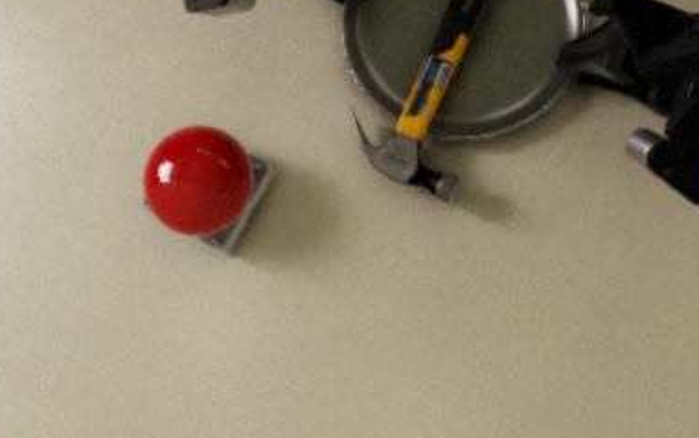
* **estimated 3D distance, the spot at column 157, row 172 to the red button at pixel column 205, row 197:** 4.5 centimetres
* **the spot at column 407, row 424 ↔ the spot at column 197, row 225 distance:** 22.4 centimetres
* **depth to the red button at pixel column 205, row 197:** 57.8 centimetres
* **viewer distance to the spot at column 197, row 225:** 58.8 centimetres
